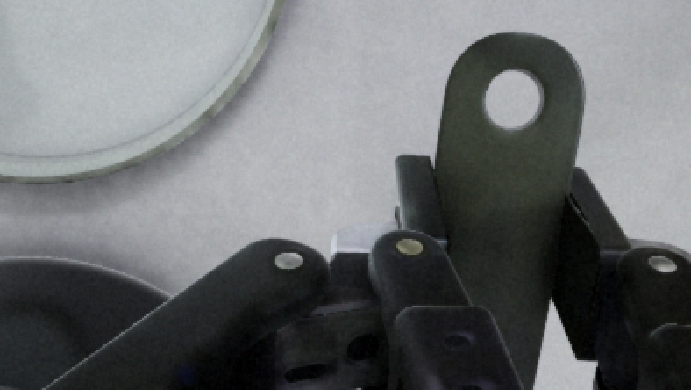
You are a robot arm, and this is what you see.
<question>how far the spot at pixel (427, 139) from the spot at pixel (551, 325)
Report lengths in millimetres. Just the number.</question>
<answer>113</answer>
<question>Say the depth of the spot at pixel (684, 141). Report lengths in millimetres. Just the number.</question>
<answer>357</answer>
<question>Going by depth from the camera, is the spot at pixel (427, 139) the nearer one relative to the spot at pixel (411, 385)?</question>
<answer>No.</answer>
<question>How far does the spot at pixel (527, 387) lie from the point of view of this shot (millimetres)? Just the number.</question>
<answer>167</answer>
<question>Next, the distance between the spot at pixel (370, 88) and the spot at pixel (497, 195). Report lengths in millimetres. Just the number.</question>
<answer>201</answer>
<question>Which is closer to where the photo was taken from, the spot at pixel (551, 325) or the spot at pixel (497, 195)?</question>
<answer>spot at pixel (497, 195)</answer>
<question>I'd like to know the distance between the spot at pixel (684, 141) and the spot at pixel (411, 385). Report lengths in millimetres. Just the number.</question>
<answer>301</answer>
